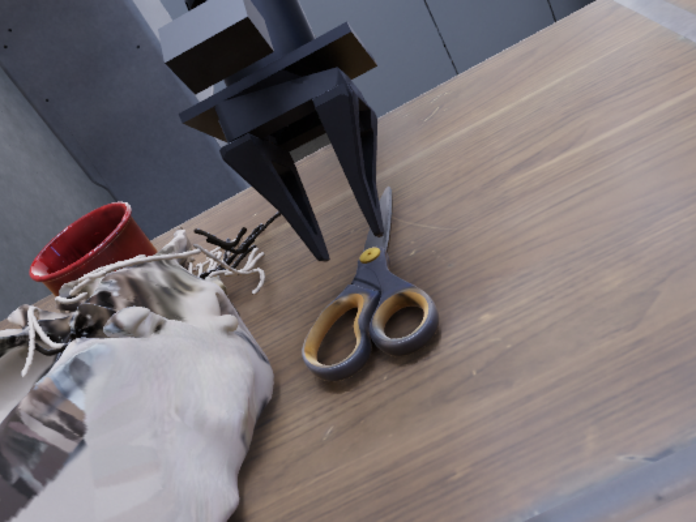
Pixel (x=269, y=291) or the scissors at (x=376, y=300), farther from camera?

pixel (x=269, y=291)

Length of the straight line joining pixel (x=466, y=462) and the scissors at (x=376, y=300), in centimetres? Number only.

13.8

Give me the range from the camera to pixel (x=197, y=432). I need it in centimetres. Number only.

38.4

